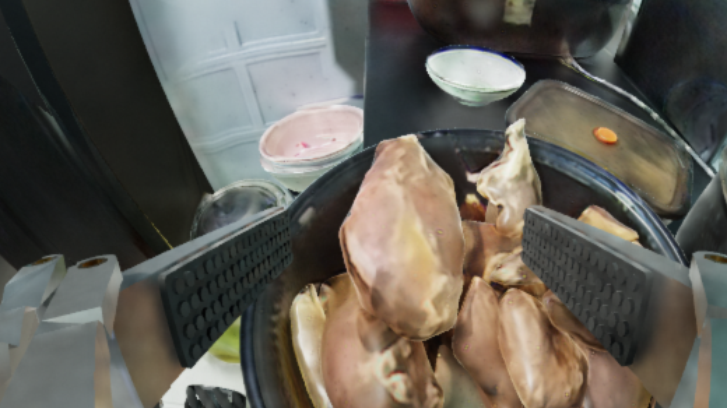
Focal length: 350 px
| approach-axis distance from fingertips to the small white bowl seen at <497, 76> | 30.7 cm |
| gripper tip distance to the meat slice seen at <490, 372> | 10.4 cm |
| the small white bowl seen at <497, 76> L-R distance from jaws | right 11.3 cm |
| hand lateral shift for the meat chunk seen at <400, 284> | left 0.3 cm |
| left/right shift for the rice cooker seen at <494, 4> | right 11.8 cm |
| horizontal and vertical gripper correction for the point at <379, 354> | left 1.3 cm, then down 6.1 cm |
| the meat wing seen at <519, 185> horizontal offset from tool tip | right 7.8 cm |
